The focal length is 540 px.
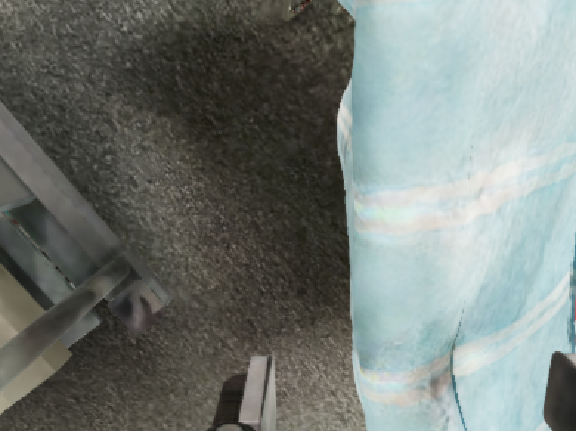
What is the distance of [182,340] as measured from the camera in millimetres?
981

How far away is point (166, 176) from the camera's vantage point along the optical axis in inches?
36.51

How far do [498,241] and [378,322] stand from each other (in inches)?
1.80

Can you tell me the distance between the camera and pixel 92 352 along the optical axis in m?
0.992

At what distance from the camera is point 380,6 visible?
0.137 metres

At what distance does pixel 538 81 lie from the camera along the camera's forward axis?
0.162 meters

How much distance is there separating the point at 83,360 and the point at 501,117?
0.998 meters

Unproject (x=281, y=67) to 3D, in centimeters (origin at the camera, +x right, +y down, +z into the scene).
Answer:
(-1.1, -22.7, 89.0)

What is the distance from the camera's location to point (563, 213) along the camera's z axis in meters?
0.205

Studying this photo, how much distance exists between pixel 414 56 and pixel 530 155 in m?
0.060

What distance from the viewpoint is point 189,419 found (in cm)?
101.2

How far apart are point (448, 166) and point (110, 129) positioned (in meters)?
0.846

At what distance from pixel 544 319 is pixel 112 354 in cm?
92.2

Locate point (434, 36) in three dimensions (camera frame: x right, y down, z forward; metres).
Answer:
(0.035, -0.042, 0.139)

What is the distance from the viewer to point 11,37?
2.941ft

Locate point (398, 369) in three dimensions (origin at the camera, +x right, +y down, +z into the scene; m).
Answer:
(0.034, 0.048, 0.163)

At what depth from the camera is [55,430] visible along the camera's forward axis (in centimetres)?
102.7
